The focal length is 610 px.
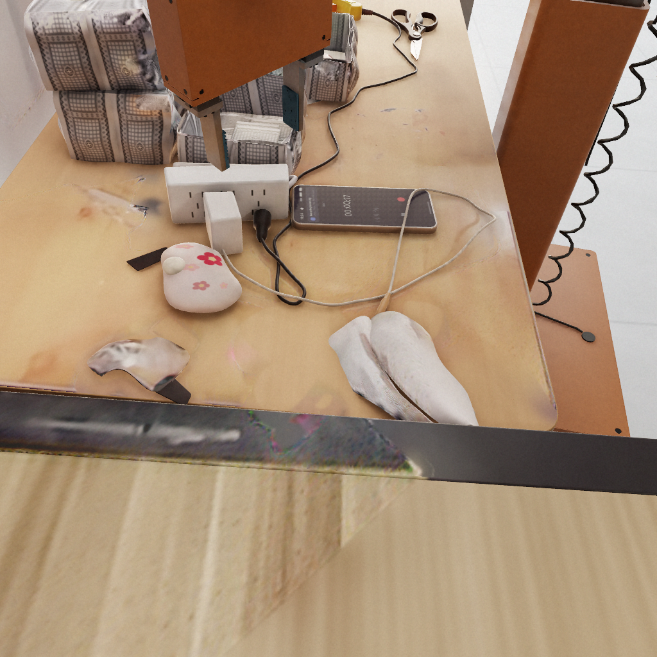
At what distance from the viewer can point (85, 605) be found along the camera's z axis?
375 mm

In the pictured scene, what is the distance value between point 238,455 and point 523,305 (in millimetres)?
336

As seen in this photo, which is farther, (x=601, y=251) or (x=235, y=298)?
(x=601, y=251)

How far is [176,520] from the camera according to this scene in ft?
1.365

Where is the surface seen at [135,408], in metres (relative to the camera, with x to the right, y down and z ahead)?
(-0.152, 0.063, 0.476)

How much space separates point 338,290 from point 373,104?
0.407 metres

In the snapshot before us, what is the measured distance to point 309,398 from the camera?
0.521m

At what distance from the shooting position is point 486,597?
394 millimetres

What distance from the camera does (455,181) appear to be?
0.770m

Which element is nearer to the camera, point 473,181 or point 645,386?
point 473,181

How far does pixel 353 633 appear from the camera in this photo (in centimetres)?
37.4

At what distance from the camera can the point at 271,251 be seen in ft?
2.093

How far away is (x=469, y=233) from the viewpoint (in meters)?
0.696

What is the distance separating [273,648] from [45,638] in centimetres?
13.5

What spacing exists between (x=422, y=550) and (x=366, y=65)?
2.684 feet

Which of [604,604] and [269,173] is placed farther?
[269,173]

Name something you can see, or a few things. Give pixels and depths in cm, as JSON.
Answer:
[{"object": "white charging cable", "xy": [386, 296], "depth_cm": 60.5}, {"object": "crumpled plastic wrapper", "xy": [156, 373], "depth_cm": 52.4}, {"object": "black phone", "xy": [353, 203], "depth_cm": 70.5}, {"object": "white cloth", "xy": [358, 338], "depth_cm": 55.6}, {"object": "white charger plug", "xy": [217, 212], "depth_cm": 61.5}, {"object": "black scissors", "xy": [414, 38], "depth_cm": 105.4}]

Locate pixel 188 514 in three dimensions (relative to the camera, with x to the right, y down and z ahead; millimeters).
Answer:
(-97, 129, 419)
